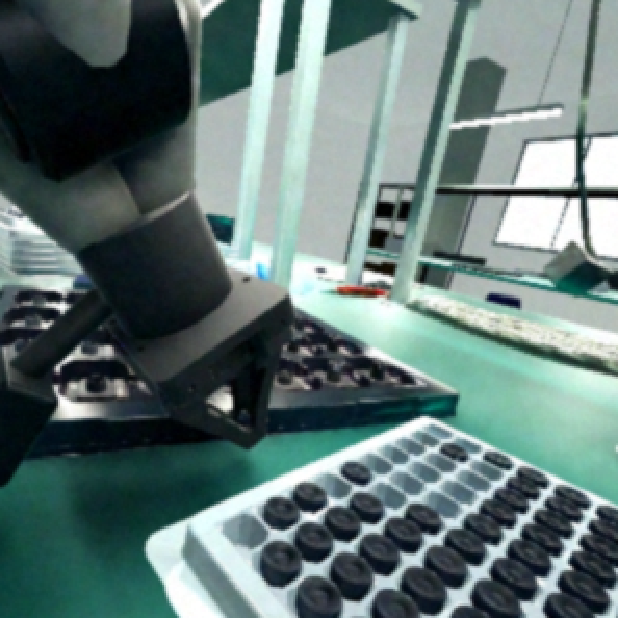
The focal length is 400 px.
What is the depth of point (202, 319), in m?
0.17
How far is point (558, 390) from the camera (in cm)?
48.6
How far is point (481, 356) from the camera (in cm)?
58.6
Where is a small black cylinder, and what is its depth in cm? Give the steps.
Location: (281, 571)
Endpoints: (260, 564), (301, 564)
Apparent span = 301 - 260 = 41 px
Physical span ≈ 1.4 cm
Depth = focal length · physical span / apparent span = 400 · 1.4 / 41 = 13.7 cm
